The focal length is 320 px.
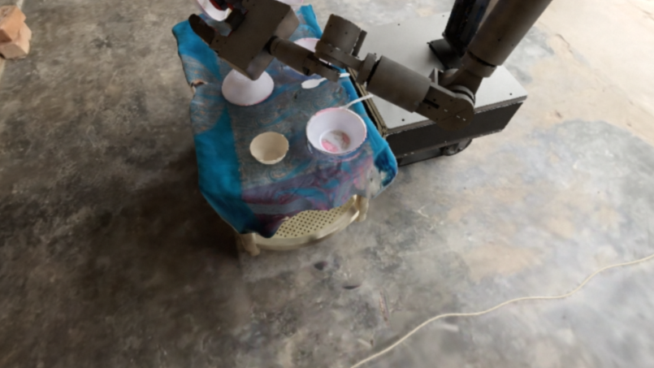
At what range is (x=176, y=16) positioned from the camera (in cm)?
199.8

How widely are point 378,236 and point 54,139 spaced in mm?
1551

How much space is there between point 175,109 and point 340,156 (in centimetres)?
112.4

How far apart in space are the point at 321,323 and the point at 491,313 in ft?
1.938

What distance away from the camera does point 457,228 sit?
1.272 metres

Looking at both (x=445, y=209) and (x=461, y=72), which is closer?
(x=461, y=72)

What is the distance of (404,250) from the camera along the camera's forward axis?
47.92 inches

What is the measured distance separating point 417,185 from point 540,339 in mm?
684

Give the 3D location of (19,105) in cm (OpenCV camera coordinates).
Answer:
(-154.6, -39.5, 156.9)

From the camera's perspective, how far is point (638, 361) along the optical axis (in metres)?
1.035

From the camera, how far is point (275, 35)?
2.307ft

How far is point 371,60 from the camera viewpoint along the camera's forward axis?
0.604 metres

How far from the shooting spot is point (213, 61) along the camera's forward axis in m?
1.040

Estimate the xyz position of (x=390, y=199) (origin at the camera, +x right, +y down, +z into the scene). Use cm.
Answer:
(26.5, 6.7, 133.7)

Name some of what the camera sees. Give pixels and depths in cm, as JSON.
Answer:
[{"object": "cream container", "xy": [265, 145], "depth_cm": 83.8}, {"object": "brick", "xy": [0, 18], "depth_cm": 172.5}]

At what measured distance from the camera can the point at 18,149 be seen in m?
1.423

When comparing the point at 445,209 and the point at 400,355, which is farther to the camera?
the point at 445,209

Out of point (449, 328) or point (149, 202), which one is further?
point (149, 202)
